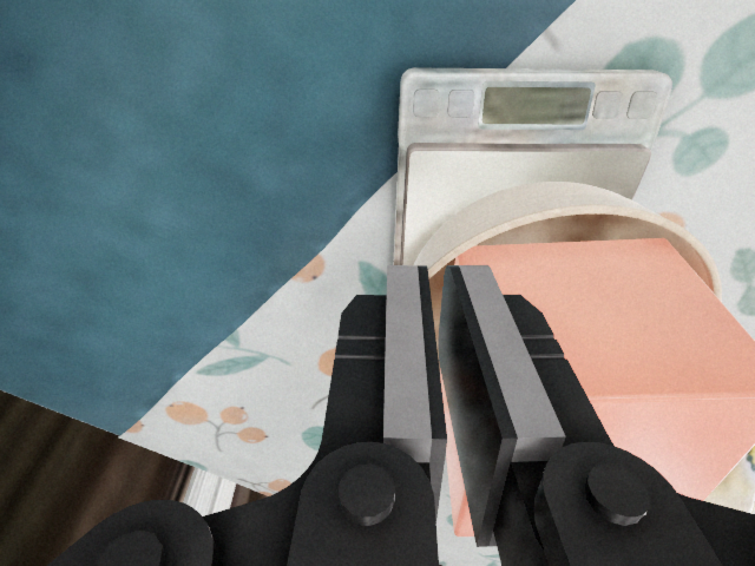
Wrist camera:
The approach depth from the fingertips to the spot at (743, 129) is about 13.9 cm.
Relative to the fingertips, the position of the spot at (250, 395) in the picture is lower.
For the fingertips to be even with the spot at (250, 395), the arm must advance 16.0 cm.
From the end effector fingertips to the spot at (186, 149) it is 17.2 cm.
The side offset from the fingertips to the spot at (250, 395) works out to 9.8 cm left.
